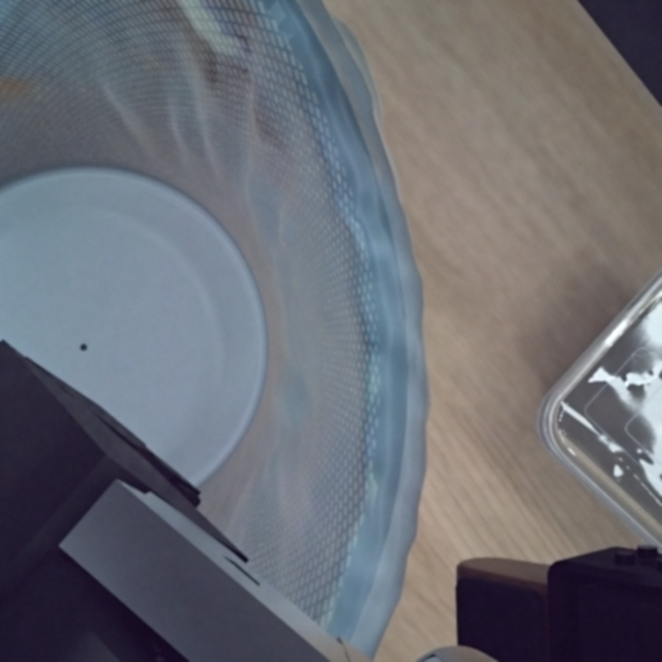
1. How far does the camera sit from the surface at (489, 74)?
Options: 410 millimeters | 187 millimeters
410 millimeters
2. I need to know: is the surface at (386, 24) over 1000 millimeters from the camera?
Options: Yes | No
No
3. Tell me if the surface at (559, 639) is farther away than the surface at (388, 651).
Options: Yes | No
No
